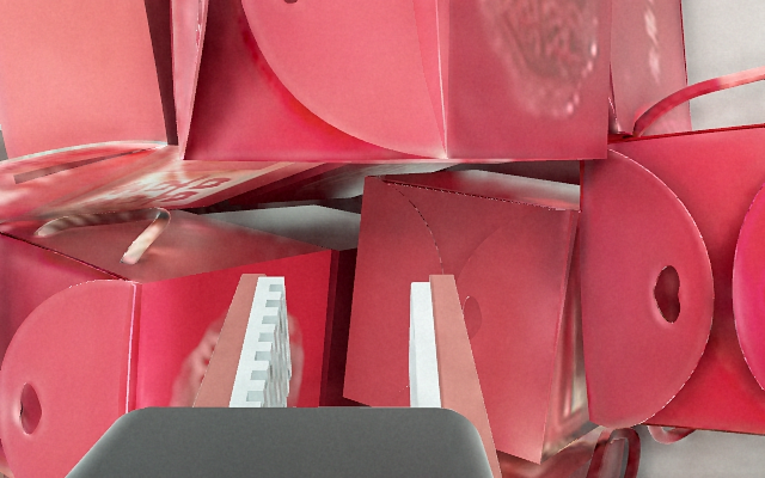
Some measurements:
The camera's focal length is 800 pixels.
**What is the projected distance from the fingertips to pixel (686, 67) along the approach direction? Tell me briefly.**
19.6 centimetres forward.

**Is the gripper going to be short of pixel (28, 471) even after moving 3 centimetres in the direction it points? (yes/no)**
Yes.

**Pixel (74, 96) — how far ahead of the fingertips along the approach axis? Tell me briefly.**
Around 10.4 centimetres forward.

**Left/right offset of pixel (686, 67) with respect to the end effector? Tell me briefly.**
About 12.5 centimetres right.

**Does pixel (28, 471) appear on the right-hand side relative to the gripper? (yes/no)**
No.

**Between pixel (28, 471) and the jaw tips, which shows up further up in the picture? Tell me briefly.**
In the picture, the jaw tips appear further up.

